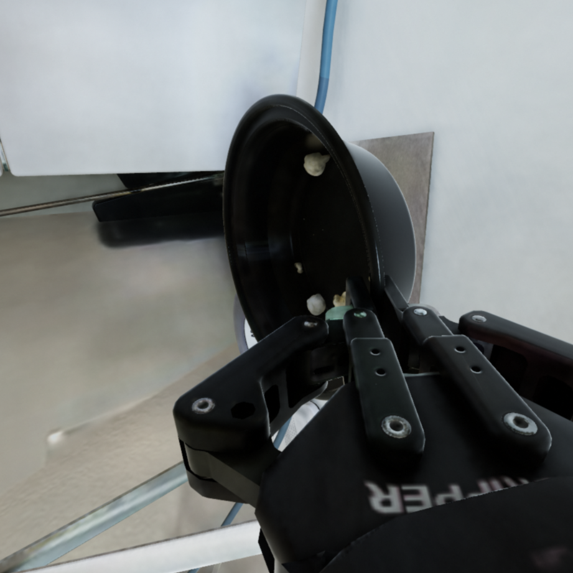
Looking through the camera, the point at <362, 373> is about 3.5in away.
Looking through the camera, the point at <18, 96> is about 28.1in away.
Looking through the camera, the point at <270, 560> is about 2.7in away.
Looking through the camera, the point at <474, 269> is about 9.2in away.
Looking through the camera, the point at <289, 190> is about 11.1in away.
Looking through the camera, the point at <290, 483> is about 2.7in away.
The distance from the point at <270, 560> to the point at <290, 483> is 0.7in.
